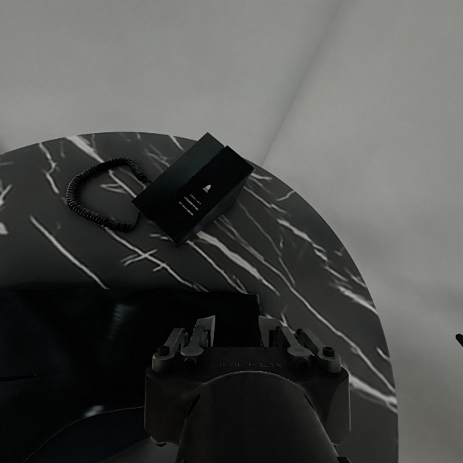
Question: In the real world, how long is the black desk phone seen at 178,227, in inches? Tell me briefly.
Answer: Around 7.6 inches long.

Question: Exceeds 4.8 inches in width: the black desk phone seen at 178,227? Yes or no?
Answer: no

Question: How far away from the viewer does the phone handset sit, in inches? Tell me briefly.
Answer: About 16.2 inches from the camera.

Question: I need to know which of the black phone cord and the black desk phone seen at 178,227 is farther from the camera. Tell me briefly.
Answer: The black phone cord.

